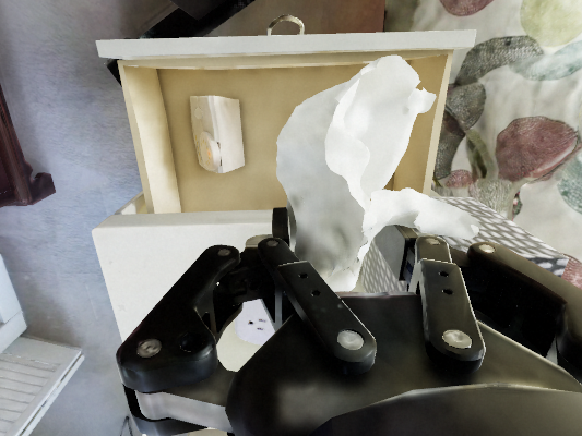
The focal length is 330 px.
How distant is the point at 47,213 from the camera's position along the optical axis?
1076 millimetres

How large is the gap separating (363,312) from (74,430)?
1989mm

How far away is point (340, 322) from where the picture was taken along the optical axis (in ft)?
0.272

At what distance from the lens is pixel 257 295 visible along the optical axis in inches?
5.04

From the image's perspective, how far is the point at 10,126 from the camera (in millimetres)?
871

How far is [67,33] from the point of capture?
2.880 ft

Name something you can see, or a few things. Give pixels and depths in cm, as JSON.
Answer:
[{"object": "white paper towel", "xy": [316, 144], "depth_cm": 9.5}]

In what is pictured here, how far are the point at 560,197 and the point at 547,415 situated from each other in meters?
0.530

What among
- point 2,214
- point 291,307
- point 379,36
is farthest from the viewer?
point 2,214

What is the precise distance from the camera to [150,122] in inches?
16.86

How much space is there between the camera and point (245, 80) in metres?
0.477

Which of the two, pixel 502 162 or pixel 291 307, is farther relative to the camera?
pixel 502 162

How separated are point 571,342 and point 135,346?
0.111 metres

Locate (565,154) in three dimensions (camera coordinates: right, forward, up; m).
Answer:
(0.408, 0.508, 0.095)

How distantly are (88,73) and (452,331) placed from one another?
1.137 m

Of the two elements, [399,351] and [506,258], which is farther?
[506,258]

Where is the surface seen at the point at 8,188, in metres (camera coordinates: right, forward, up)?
(-0.807, 0.889, 0.085)

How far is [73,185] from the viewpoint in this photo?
1.042m
